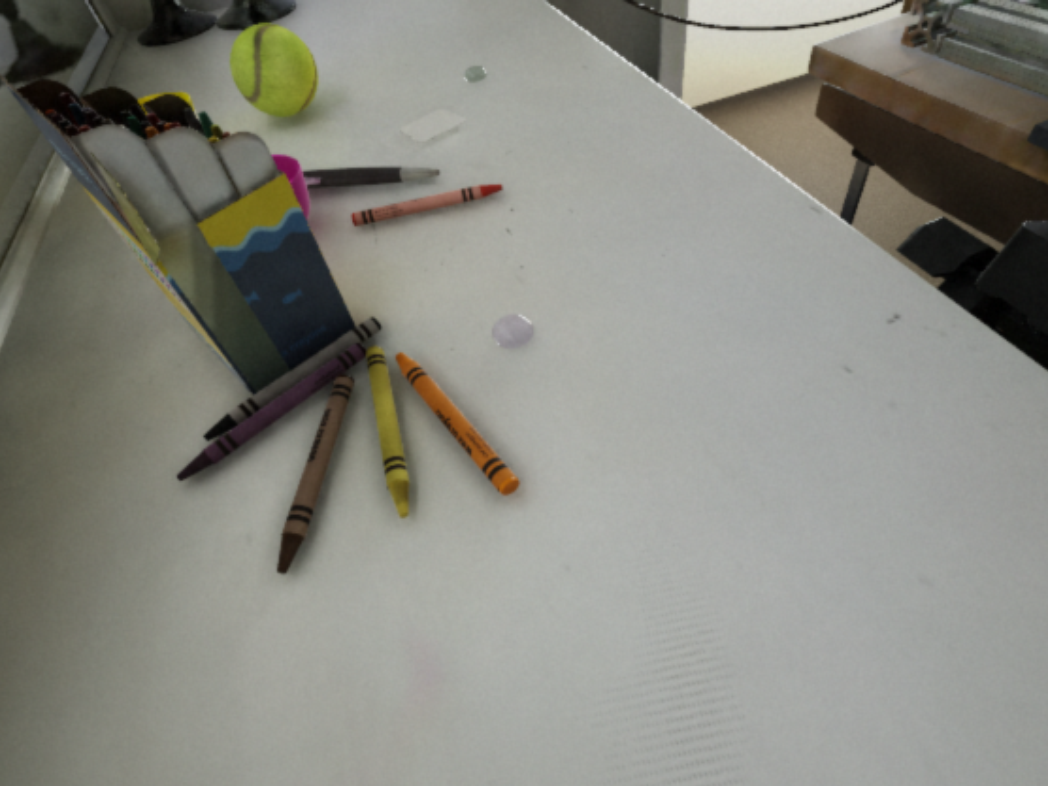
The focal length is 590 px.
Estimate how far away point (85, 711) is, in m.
0.19
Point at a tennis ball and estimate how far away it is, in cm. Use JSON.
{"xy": [279, 70], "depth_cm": 43.7}
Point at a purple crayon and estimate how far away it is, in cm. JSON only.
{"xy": [225, 443], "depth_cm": 24.7}
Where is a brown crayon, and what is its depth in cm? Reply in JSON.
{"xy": [317, 462], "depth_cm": 23.2}
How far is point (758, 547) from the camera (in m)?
0.19
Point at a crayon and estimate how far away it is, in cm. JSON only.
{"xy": [428, 204], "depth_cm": 35.1}
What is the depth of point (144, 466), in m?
0.26
